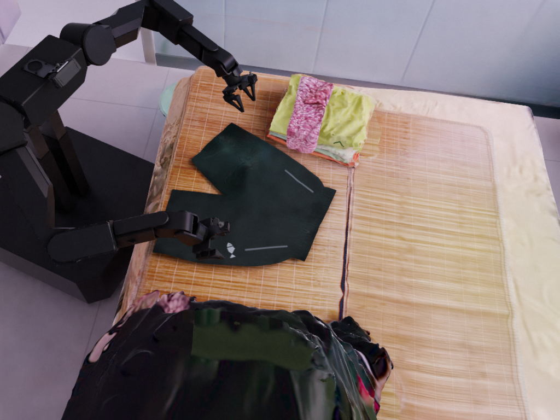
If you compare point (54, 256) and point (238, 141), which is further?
point (238, 141)

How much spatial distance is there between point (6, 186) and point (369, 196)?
1.459 meters

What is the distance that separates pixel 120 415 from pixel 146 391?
2.77 inches

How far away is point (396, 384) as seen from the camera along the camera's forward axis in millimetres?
1511

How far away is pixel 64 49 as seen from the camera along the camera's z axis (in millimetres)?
1438

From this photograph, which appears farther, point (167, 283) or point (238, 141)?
point (238, 141)

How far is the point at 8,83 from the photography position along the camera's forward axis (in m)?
1.348

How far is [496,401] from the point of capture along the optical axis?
4.952ft

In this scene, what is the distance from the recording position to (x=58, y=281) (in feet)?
6.294

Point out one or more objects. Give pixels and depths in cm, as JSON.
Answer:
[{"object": "folded clothes", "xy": [341, 157], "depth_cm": 188.8}, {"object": "pink patterned garment", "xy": [305, 111], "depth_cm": 187.6}]

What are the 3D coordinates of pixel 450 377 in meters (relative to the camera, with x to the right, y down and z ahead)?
(0.530, 0.520, 1.539)

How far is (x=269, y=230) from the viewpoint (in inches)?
68.13

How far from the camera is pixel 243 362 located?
1.159 m

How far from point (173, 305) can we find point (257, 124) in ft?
3.120

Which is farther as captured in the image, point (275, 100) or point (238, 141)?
point (275, 100)

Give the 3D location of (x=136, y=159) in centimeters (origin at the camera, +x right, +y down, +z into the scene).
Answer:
(-62.2, -21.7, 215.1)

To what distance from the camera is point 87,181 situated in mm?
2068

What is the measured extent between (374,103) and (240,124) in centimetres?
54.0
